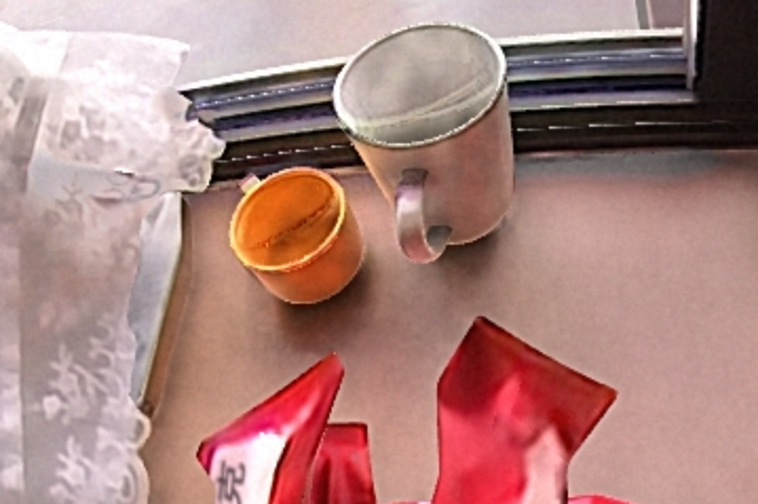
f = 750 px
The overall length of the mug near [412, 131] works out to 12 centimeters.
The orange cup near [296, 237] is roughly 7 centimeters across.
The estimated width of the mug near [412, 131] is 8 centimeters.
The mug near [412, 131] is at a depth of 42 centimeters.
